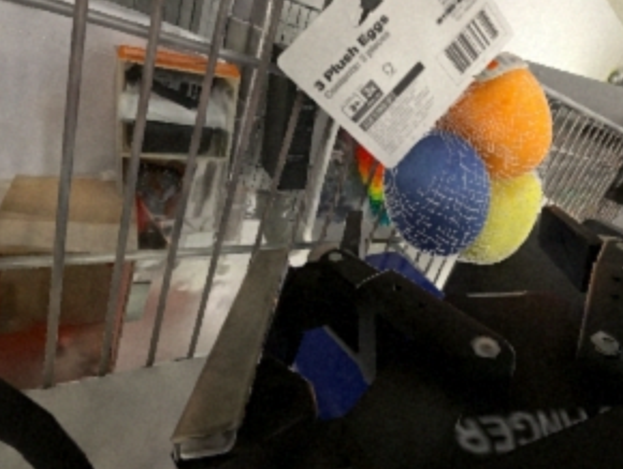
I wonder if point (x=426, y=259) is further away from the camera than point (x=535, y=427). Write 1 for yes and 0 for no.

1

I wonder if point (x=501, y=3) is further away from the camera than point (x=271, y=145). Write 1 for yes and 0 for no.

1

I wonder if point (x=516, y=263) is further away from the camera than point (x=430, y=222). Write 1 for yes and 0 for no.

1

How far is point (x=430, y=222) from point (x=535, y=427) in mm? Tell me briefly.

123 millimetres or so.

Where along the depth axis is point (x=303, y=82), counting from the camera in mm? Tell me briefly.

Point (x=303, y=82) sits about 146 millimetres away.

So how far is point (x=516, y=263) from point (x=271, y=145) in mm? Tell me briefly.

That's roughly 592 millimetres.

